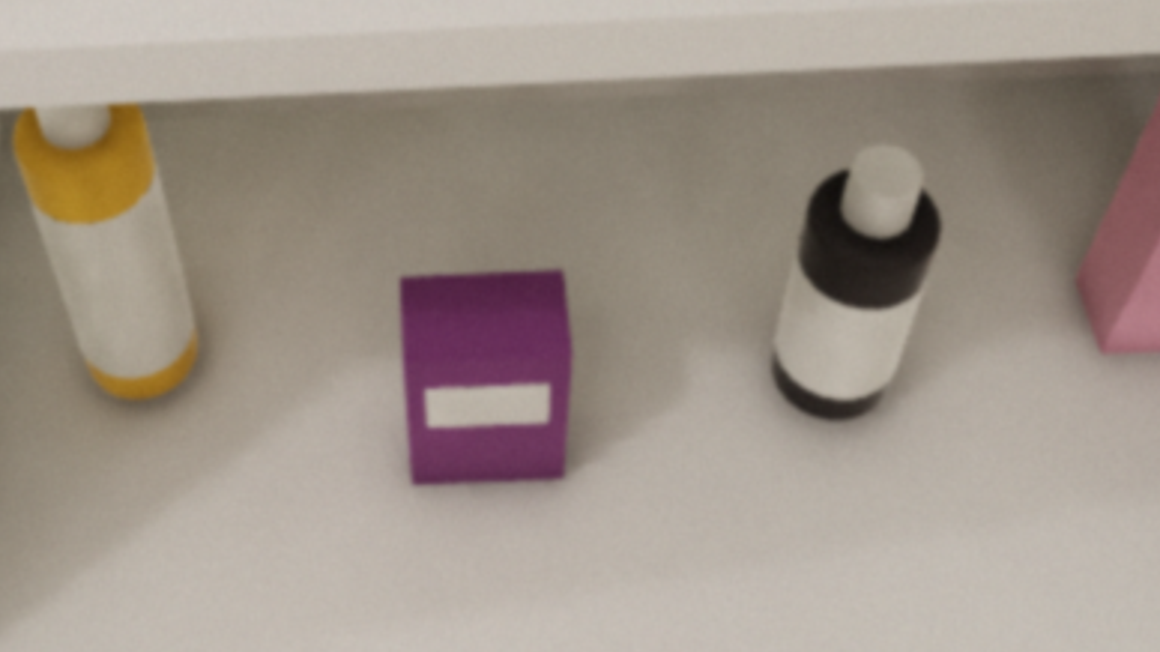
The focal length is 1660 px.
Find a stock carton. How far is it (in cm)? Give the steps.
Position in the image: (473, 327)
Opposite edges: (404, 381), (570, 374)
Size in the image = √((570 - 404)² + (381 - 374)²) = 166 px
True size ≈ 6.3 cm
Depth = focal length × true size / size in the image = 1660 × 6.3 / 166 = 63.0 cm
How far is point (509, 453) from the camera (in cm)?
67.7
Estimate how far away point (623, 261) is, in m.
0.764
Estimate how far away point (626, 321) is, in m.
0.743
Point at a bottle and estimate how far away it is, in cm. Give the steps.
Position in the image: (121, 294)
Opposite edges: (50, 263), (171, 230)
Size in the image = √((171 - 50)² + (263 - 230)²) = 125 px
True size ≈ 5.0 cm
Depth = focal length × true size / size in the image = 1660 × 5.0 / 125 = 66.4 cm
